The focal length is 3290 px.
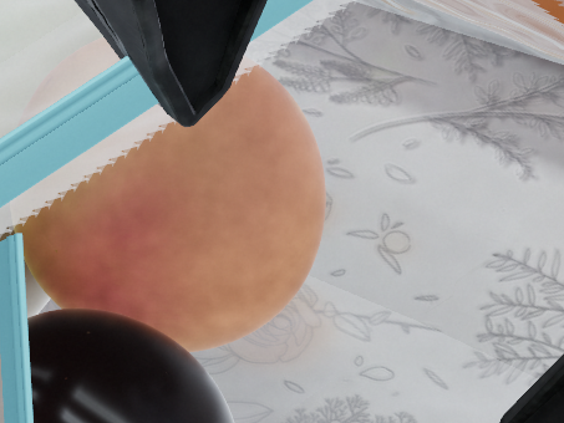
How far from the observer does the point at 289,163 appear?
0.747m

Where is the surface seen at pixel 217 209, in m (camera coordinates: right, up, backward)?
(-0.014, 0.000, -0.736)

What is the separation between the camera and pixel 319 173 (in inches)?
29.90

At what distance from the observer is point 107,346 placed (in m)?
0.675

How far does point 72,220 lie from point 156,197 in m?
0.020

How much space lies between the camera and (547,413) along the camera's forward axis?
0.547 metres

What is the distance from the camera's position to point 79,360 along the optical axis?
2.200ft

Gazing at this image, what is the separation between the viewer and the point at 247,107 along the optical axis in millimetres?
744

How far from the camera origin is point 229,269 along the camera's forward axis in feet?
2.432

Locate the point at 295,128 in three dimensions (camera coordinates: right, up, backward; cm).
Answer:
(0.3, 1.9, -75.3)

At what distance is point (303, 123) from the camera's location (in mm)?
759

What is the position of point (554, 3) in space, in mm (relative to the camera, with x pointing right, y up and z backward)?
(74, 57, -896)

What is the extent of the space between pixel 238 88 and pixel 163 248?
0.135 feet

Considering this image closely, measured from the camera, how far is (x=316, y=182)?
0.756 m

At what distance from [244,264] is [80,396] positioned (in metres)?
0.088

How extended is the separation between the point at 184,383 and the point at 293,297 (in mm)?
94
